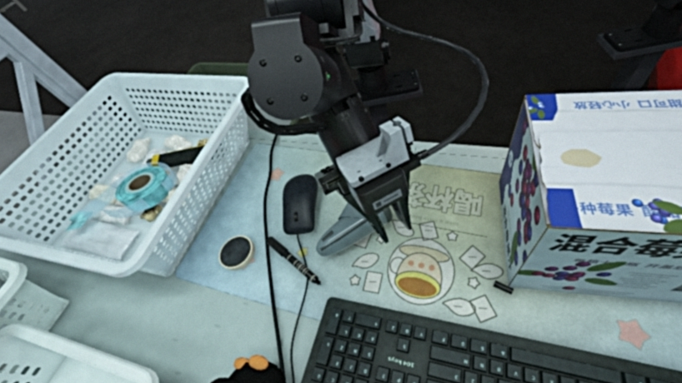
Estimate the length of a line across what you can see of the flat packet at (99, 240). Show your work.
Actual span ≈ 6.3 cm
Edges: (96, 253), (104, 222)
Span in pixels = √((104 − 96)² + (253 − 222)²) = 32 px
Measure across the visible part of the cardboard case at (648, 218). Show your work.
Actual span ≈ 25.2 cm
Edges: (648, 91), (648, 299)
Span in pixels = 299 − 91 = 208 px
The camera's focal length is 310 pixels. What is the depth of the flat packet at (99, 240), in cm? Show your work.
Depth = focal length × actual span / span in pixels = 310 × 6.3 / 32 = 61.0 cm
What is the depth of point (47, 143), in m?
0.618
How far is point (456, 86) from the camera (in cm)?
177.8
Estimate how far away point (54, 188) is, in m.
0.628
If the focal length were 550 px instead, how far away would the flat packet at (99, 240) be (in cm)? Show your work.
Depth = focal length × actual span / span in pixels = 550 × 6.3 / 32 = 108.3 cm
